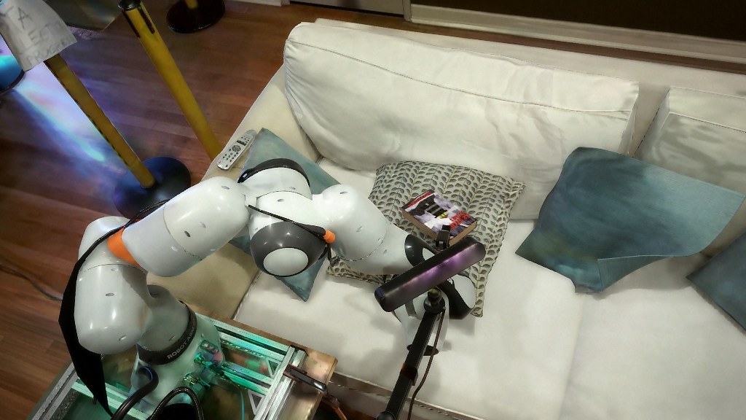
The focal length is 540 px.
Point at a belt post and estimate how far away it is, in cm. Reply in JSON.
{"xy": [38, 33], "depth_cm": 177.7}
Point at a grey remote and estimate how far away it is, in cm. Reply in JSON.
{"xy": [232, 155], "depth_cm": 164.5}
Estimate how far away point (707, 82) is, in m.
1.44
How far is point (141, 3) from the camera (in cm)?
158.5
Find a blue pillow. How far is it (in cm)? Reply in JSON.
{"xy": [597, 222], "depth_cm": 139.0}
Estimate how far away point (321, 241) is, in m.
0.84
